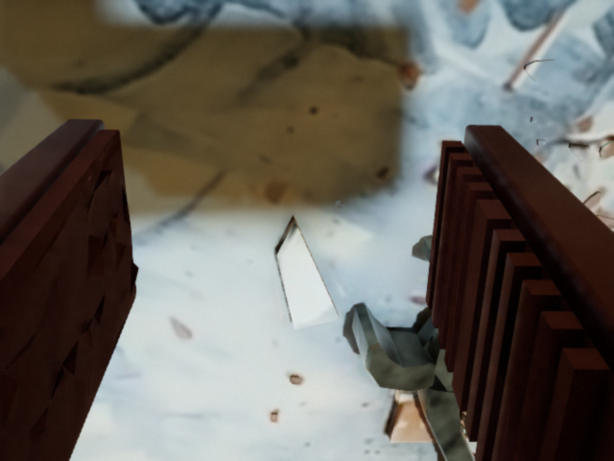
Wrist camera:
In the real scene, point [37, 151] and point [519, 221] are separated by 0.045m, point to point.
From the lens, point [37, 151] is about 0.066m away.
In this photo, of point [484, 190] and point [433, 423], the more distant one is point [433, 423].
